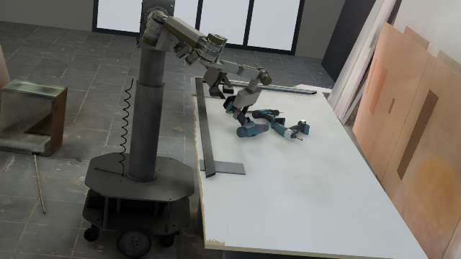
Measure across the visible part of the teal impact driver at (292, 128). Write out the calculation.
Physical size ≈ 20.1 cm
Edge pixels: (273, 125), (308, 131)
Size in the image = √((308 - 273)² + (131 - 125)²) = 36 px
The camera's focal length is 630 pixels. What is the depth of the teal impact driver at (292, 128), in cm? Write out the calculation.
Distance from the camera = focal length · physical size / size in the image = 630 · 20.1 / 36 = 351.8 cm
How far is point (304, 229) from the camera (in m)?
2.485
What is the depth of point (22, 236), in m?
3.643
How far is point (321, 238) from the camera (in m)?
2.437
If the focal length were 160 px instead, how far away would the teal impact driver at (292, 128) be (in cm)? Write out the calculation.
Distance from the camera = focal length · physical size / size in the image = 160 · 20.1 / 36 = 89.3 cm
